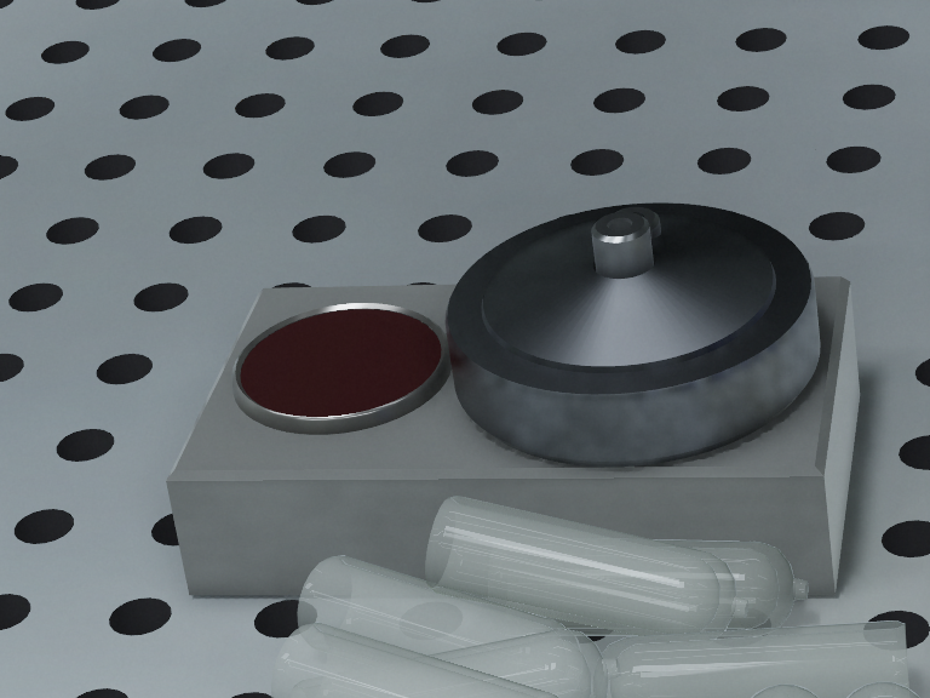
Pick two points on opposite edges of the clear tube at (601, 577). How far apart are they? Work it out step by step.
Actual size ≈ 4.9 cm
Edge pixels: (428, 540), (748, 609)
Size in pixels = √((748 − 428)² + (609 − 540)²) = 327 px
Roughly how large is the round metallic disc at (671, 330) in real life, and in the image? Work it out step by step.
Actual size ≈ 5.8 cm
Edge pixels: (449, 355), (817, 314)
Size in pixels = √((817 − 449)² + (355 − 314)²) = 370 px
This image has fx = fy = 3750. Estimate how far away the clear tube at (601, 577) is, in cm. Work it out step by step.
Distance from the camera = focal length × actual size ÷ size in pixels = 3750 × 4.9 ÷ 327 = 56.2 cm
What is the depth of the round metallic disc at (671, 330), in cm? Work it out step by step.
Distance from the camera = focal length × actual size ÷ size in pixels = 3750 × 5.8 ÷ 370 = 58.8 cm
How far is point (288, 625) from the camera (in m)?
0.61
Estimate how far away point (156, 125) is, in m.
0.75
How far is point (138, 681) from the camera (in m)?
0.59
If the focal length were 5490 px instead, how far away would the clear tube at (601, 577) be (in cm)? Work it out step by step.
Distance from the camera = focal length × actual size ÷ size in pixels = 5490 × 4.9 ÷ 327 = 82.3 cm
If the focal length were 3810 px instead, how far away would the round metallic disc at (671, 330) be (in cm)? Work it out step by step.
Distance from the camera = focal length × actual size ÷ size in pixels = 3810 × 5.8 ÷ 370 = 59.7 cm
